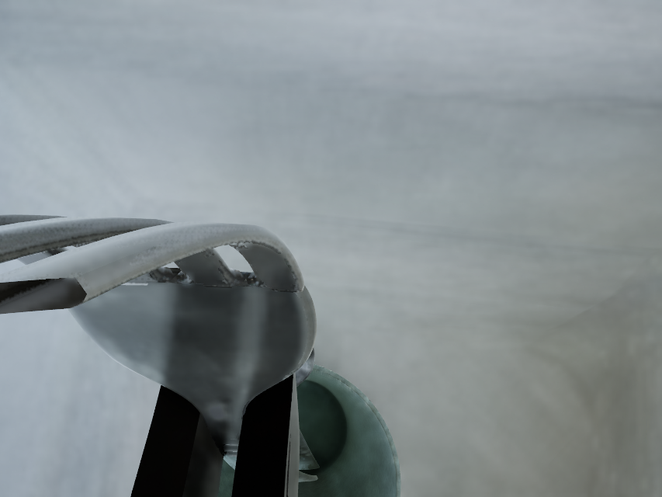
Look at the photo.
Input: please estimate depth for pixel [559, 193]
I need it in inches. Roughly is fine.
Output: Approximately 10 in.
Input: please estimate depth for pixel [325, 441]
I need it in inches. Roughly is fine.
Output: Approximately 13 in.
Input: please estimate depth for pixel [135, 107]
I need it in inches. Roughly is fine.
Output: Approximately 8 in.
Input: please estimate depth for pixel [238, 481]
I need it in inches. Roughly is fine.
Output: Approximately 3 in.
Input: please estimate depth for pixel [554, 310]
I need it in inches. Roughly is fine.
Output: Approximately 13 in.
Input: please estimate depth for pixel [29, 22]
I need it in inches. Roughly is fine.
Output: Approximately 7 in.
